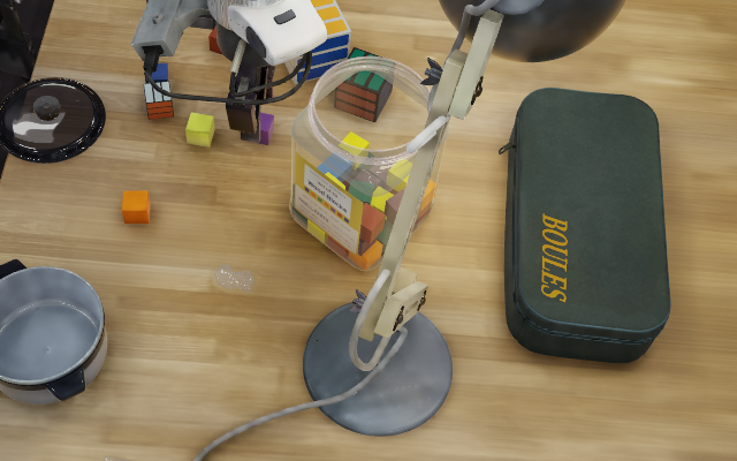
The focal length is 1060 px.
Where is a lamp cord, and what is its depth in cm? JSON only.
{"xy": [374, 373], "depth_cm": 100.3}
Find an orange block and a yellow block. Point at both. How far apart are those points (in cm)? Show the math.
Orange block: pixel (133, 210), depth ~ 112.0 cm
Yellow block: pixel (205, 131), depth ~ 118.3 cm
Offset across the image ~ 11.1 cm
Depth offset = 118.3 - 112.0 = 6.3 cm
Straight-line distance = sqrt(offset across the image**2 + depth offset**2) = sqrt(11.1**2 + 6.3**2) = 12.8 cm
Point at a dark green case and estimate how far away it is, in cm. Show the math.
Position in the image: (579, 180)
Opposite edges: (504, 228), (664, 222)
Apparent size = sqrt((664 - 504)**2 + (228 - 222)**2) = 160 px
Real size ~ 16.6 cm
Depth = focal length * real size / apparent size = 1060 * 16.6 / 160 = 110.0 cm
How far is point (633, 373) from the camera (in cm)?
108.8
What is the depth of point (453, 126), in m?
1.247
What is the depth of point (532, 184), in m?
1.118
